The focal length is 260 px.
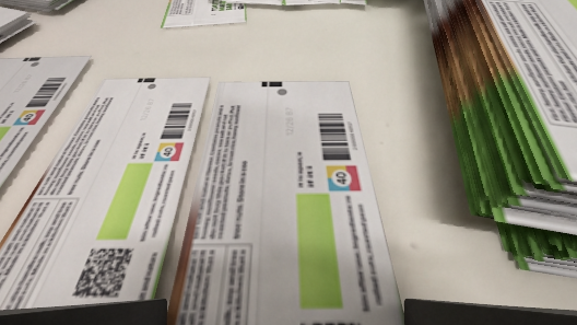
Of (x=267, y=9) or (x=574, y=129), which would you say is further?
(x=267, y=9)

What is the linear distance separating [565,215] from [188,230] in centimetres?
13.2

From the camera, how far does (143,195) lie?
0.438 feet

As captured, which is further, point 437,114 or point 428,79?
point 428,79

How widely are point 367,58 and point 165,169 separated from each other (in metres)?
0.169

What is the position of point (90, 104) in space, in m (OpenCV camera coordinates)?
(-0.133, -0.039, 0.173)

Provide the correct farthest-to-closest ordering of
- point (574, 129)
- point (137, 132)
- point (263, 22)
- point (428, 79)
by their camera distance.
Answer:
point (263, 22) → point (428, 79) → point (137, 132) → point (574, 129)

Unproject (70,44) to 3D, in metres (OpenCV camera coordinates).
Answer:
(-0.188, -0.102, 0.222)

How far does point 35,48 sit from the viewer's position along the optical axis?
0.718 feet

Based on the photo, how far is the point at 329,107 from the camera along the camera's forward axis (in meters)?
0.144

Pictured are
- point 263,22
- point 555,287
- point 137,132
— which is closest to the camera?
point 555,287

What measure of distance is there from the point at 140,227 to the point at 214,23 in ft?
0.640

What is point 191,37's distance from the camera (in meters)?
0.227

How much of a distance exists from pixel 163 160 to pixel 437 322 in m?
0.140

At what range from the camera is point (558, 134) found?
0.275 ft

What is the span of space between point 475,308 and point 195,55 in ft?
0.746

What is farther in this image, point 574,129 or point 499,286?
point 499,286

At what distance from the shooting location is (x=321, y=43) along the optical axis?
0.221 metres

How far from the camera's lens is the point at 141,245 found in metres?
0.119

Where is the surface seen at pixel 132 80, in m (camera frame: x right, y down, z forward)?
(-0.113, -0.059, 0.187)

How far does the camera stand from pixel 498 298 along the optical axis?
4.35 inches

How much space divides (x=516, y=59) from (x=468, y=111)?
0.081 feet

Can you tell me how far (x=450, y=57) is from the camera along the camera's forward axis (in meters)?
0.143
